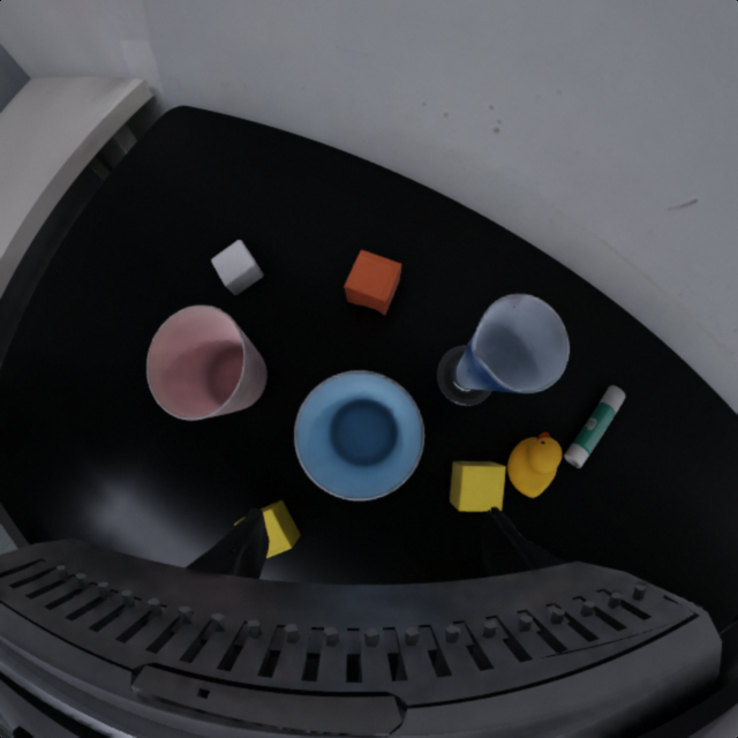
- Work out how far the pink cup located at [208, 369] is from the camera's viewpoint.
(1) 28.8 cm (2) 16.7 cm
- 1
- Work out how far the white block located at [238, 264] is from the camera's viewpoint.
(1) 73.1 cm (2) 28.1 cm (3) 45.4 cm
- 2
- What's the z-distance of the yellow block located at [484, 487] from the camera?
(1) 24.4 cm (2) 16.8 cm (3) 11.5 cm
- 1
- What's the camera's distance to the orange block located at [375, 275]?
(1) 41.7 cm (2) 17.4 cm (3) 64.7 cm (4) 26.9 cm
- 4
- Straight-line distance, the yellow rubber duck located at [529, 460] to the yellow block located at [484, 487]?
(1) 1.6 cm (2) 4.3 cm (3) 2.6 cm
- 2
